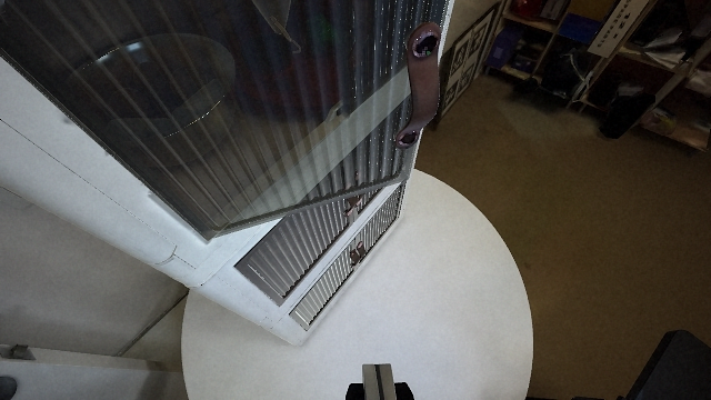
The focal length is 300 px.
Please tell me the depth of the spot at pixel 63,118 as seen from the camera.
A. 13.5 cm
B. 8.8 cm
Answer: A
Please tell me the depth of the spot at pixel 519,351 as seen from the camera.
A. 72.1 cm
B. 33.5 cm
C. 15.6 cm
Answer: A
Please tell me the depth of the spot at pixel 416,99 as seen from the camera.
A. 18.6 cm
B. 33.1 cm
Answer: A
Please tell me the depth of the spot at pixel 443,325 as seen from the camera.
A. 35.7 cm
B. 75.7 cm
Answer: B
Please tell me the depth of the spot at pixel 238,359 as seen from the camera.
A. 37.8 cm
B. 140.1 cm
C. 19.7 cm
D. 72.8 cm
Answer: D
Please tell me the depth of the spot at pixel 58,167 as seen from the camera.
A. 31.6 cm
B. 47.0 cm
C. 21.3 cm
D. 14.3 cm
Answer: D
